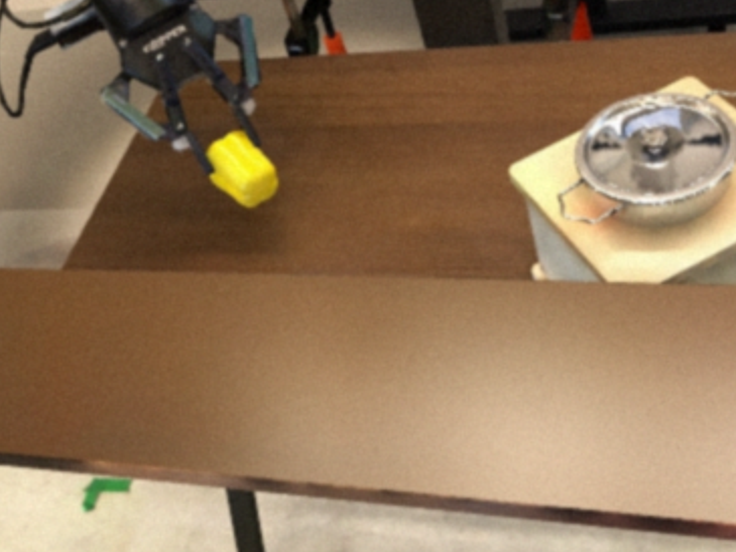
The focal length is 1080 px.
the yellow bell pepper at (247, 168) z distance from camera	875 millimetres
deeper of pixel (194, 530) and the silver pot lid at (686, 158)	pixel (194, 530)
pixel (537, 361) camera range	605 millimetres
distance the silver pot lid at (686, 158) to the yellow bell pepper at (247, 168)	363 millimetres
distance camera to pixel (569, 530)	1456 millimetres
